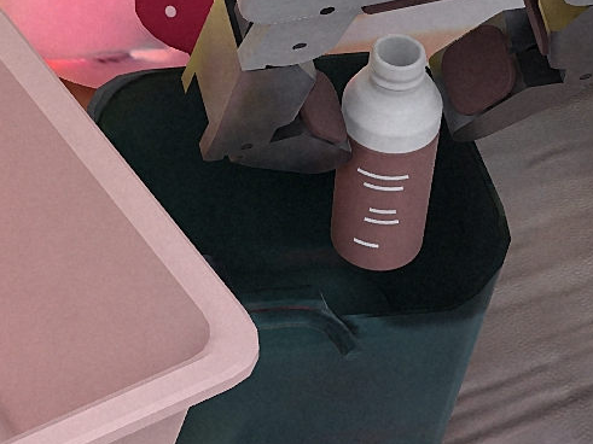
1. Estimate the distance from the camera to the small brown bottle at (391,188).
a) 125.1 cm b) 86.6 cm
b)
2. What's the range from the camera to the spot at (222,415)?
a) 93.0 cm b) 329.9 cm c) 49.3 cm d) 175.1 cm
a)
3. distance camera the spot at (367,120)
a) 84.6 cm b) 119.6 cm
a)
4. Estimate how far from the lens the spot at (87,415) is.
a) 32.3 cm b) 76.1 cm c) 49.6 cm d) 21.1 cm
b)
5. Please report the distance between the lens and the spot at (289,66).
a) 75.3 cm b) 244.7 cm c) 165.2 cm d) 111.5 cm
a)
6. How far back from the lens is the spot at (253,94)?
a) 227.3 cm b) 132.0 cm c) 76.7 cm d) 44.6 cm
c)
